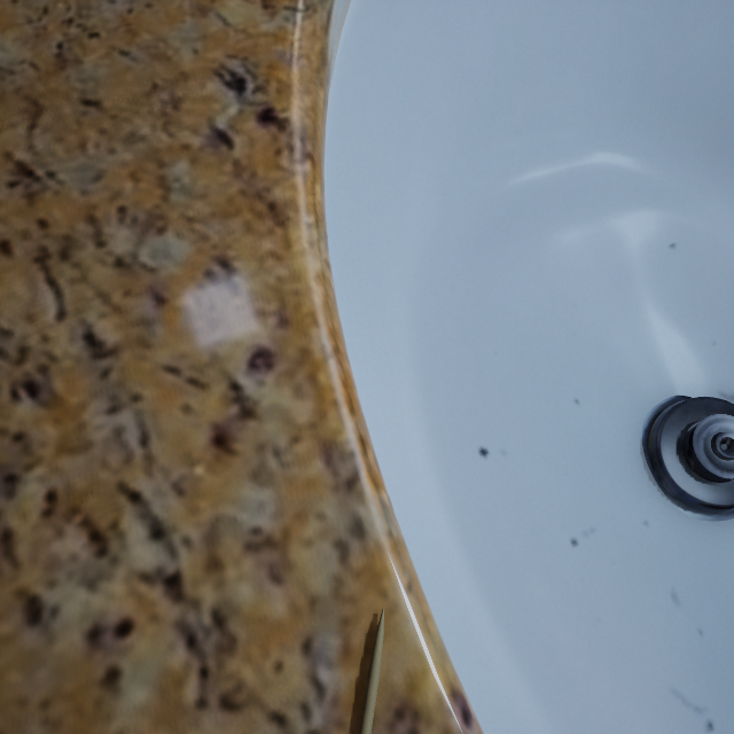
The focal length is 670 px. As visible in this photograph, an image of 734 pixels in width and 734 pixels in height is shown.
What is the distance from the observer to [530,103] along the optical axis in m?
0.28

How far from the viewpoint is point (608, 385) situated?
0.30 meters

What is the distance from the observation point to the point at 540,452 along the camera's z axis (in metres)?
0.27

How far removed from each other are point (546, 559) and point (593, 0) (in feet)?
0.71

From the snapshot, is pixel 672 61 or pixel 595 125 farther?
pixel 595 125

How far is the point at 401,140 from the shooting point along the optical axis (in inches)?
9.72

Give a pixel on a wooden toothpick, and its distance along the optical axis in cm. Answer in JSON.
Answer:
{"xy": [371, 705], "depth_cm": 11.1}

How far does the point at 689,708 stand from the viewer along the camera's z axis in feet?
0.78

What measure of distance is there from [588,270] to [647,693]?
17.3cm

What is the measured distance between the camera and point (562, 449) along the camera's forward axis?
0.28 m

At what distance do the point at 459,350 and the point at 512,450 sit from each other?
4.6 centimetres

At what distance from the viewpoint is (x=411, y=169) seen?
10.05 inches

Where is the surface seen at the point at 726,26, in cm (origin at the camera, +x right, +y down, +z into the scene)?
(14.1, -13.3, 26.2)

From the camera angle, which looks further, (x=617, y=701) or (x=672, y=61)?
(x=672, y=61)

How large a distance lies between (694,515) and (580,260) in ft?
0.39

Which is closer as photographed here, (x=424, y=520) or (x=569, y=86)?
(x=424, y=520)

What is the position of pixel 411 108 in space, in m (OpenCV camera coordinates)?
(0.016, -0.096, 0.249)

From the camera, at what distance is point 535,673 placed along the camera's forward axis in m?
0.23
